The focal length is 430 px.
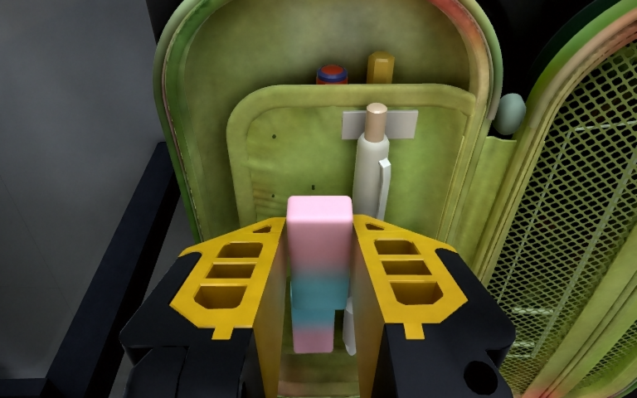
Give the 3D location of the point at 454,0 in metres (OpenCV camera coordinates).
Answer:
(0.035, -0.050, 0.110)

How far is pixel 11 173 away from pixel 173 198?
319mm

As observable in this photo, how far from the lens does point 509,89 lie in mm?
153

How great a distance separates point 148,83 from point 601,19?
1.963 ft

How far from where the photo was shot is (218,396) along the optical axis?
0.228 feet

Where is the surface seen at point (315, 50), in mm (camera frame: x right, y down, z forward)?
(-1, -48, 139)

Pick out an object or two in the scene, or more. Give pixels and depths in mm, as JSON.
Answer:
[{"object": "white pen", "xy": [369, 172], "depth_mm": 143}, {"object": "yellow pencil", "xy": [376, 68], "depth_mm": 136}, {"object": "pink blue eraser", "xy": [315, 225], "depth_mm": 126}]

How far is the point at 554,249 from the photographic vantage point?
0.18 metres

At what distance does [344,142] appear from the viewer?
0.485ft

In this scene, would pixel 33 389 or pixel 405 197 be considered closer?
pixel 405 197

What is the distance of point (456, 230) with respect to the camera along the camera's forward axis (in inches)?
6.49

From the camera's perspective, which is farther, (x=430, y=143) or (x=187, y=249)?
(x=430, y=143)

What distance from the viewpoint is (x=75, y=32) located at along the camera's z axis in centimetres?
56.2

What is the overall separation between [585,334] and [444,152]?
12.1 cm

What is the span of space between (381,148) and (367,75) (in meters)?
0.03

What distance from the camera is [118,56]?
22.99 inches

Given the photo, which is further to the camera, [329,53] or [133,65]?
[133,65]

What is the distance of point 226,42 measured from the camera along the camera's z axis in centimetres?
13.7
